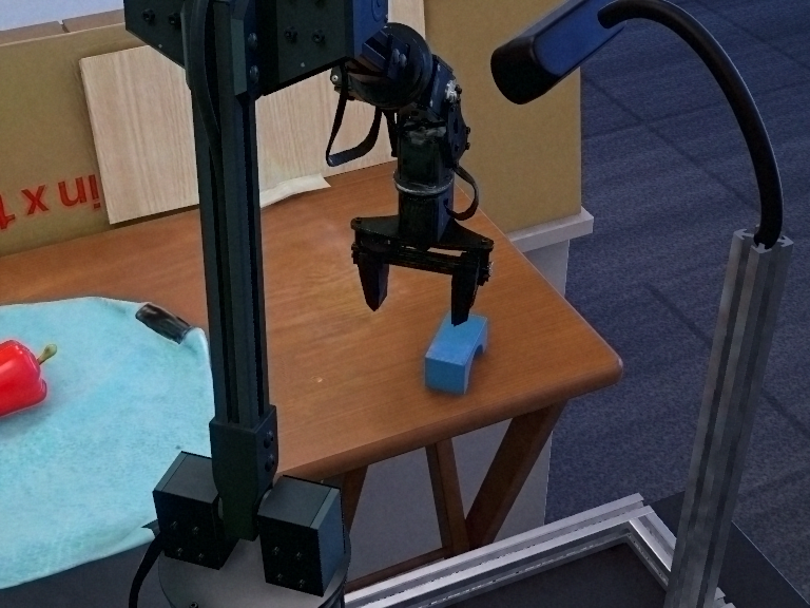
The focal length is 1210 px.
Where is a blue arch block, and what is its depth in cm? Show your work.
Pixel: (442, 354)
Endpoints: (432, 341), (472, 359)
Apparent span = √((472 - 432)² + (359 - 341)²) = 44 px
Real span ≈ 3.2 cm
Depth = focal length · real span / apparent span = 1210 · 3.2 / 44 = 88.0 cm
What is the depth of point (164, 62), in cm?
101.4
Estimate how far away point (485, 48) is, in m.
1.15
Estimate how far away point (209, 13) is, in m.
0.48
